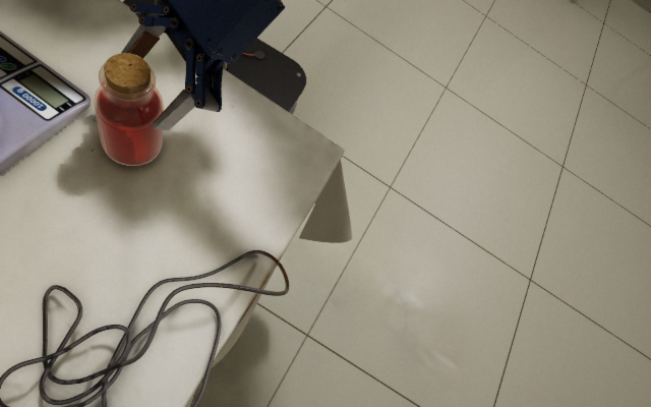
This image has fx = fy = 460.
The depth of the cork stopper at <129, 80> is 45 cm.
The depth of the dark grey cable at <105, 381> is 44 cm.
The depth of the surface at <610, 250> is 188 cm.
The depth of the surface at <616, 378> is 162 cm.
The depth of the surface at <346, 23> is 194 cm.
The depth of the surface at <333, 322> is 137 cm.
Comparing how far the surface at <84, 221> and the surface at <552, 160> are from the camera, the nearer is the surface at <84, 221>.
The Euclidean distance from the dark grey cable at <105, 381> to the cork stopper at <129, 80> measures 29 cm.
